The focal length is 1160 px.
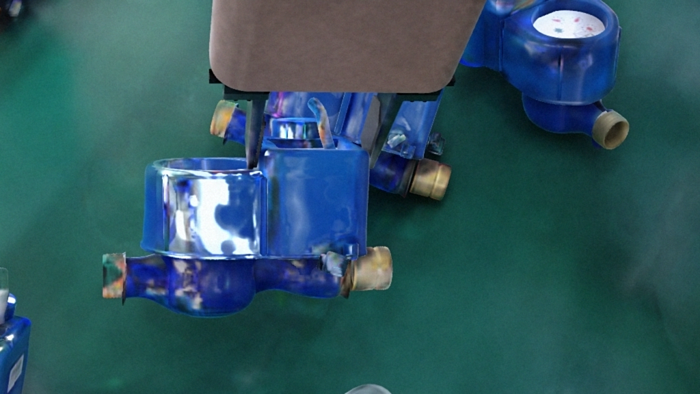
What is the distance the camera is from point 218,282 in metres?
0.763

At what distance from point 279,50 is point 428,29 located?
83 mm

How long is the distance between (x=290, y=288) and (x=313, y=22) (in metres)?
0.237

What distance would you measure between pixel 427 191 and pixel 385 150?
6.4 centimetres

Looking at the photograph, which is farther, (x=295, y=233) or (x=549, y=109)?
(x=549, y=109)

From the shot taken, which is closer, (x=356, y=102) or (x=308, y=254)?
(x=308, y=254)

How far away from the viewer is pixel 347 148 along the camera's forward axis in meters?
0.764

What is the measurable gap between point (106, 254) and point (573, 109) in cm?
41.4

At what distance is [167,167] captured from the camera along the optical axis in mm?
793

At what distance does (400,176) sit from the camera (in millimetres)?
935

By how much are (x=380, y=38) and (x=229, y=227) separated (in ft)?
0.588

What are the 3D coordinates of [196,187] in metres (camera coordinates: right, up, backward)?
(-0.099, 0.006, -0.745)

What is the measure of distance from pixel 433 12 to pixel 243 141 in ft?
1.150

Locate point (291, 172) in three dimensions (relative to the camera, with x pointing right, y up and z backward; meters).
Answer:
(-0.038, 0.016, -0.748)

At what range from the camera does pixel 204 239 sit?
0.749 m

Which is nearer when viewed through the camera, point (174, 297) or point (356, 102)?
point (174, 297)

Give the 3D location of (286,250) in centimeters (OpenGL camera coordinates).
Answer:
(-4.2, -3.5, -75.5)

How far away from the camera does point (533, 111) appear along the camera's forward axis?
98.7 centimetres

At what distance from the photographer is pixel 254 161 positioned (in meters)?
0.759

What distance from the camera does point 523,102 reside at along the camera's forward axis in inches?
39.44

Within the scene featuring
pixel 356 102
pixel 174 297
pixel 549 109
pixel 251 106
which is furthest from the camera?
pixel 549 109

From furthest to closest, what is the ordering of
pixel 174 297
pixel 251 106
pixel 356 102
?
pixel 356 102
pixel 174 297
pixel 251 106

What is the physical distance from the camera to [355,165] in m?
0.754
